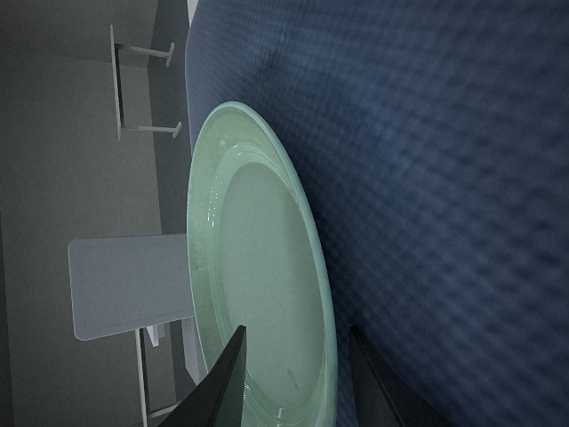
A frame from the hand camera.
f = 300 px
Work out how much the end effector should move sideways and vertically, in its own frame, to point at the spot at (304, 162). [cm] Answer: Right 0.4cm, then up 6.7cm.
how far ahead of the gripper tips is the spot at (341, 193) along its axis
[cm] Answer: 0.9cm.
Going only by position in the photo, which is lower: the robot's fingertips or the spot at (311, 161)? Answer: The robot's fingertips.
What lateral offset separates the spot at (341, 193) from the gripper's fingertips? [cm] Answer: Right 1.7cm.
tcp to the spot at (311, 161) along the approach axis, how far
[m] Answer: 0.027m.
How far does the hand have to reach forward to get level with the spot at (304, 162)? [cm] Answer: 3.2cm.
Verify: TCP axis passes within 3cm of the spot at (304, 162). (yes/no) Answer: No.
